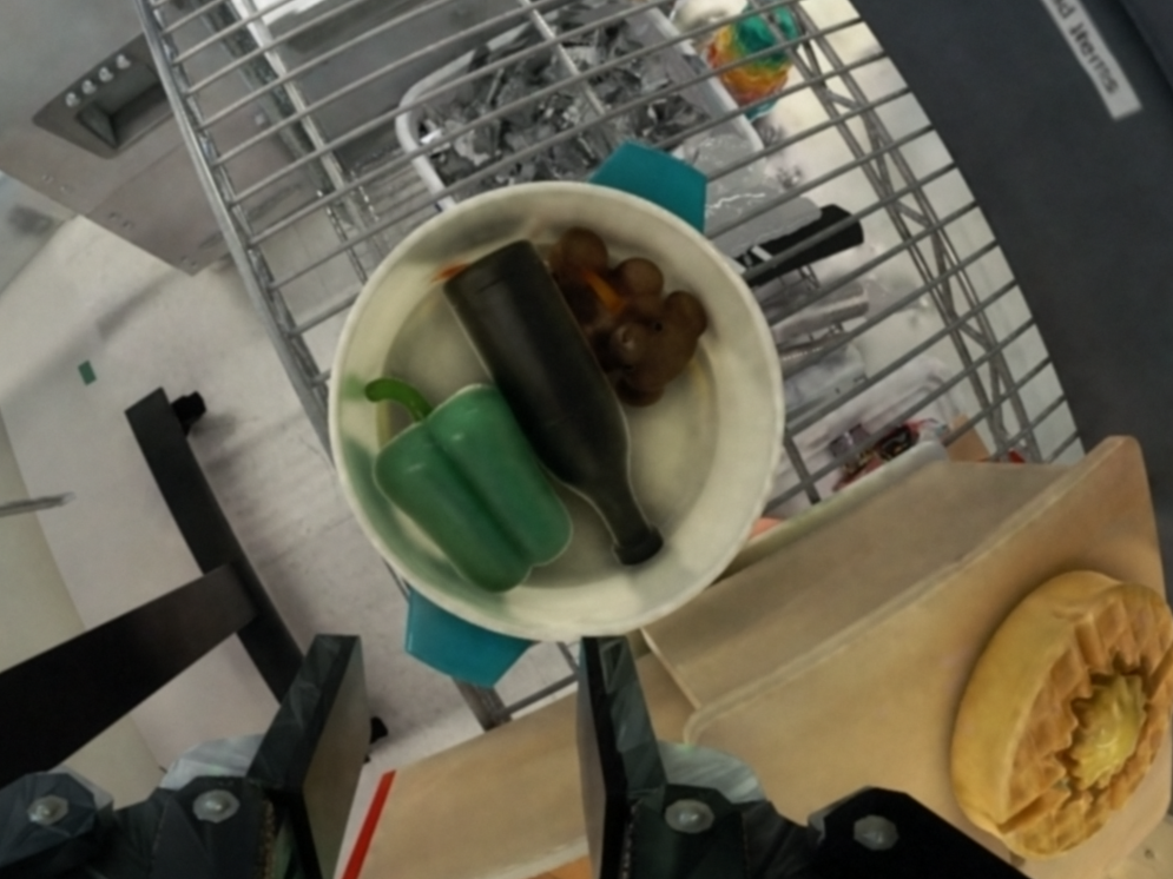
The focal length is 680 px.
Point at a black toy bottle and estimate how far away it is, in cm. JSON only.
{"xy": [508, 330], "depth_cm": 19.5}
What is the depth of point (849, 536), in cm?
20.2
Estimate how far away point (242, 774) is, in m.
0.069
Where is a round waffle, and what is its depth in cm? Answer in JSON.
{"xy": [1055, 773], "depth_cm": 10.0}
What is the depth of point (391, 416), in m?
0.228
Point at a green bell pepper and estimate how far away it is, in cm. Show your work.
Location: (440, 457)
Edge pixels: (408, 384), (519, 584)
Span in the image = sqrt((519 - 408)^2 + (584 - 384)^2) = 229 px
Real span ≈ 6.9 cm
Depth = focal length * real span / span in the image = 680 * 6.9 / 229 = 20.5 cm
